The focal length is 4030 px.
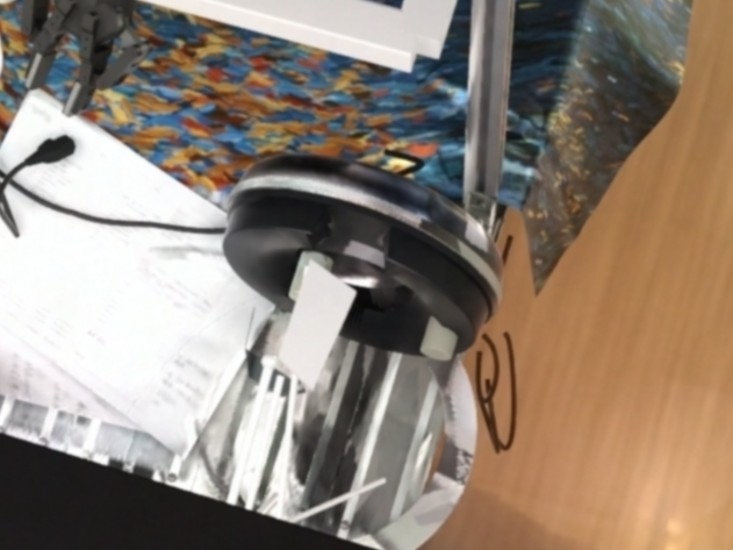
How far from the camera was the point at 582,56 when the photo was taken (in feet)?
12.284

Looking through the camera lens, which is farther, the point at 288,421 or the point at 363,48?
the point at 288,421

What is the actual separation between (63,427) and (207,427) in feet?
0.421

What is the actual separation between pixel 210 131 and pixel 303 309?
0.357m

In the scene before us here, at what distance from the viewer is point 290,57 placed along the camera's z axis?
146.30 inches

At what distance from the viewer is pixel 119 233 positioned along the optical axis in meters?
3.651

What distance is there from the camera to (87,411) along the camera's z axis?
359.3 cm

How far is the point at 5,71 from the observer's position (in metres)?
3.710

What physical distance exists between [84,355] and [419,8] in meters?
1.094

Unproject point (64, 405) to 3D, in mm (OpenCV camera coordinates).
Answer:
(-269, 116, 3595)

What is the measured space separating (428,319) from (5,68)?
0.494 m

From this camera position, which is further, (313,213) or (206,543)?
(313,213)

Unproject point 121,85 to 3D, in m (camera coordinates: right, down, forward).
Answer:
(-0.225, -0.174, 3.706)

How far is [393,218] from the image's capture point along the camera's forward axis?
3.387m

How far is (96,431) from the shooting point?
360.5cm

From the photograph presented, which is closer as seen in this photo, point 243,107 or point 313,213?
point 313,213

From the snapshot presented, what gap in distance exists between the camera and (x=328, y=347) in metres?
3.373
